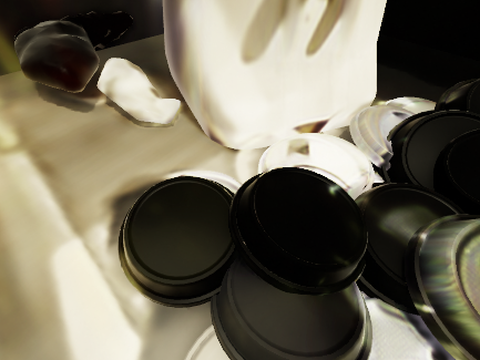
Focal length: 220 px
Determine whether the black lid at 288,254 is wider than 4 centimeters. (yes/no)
Yes
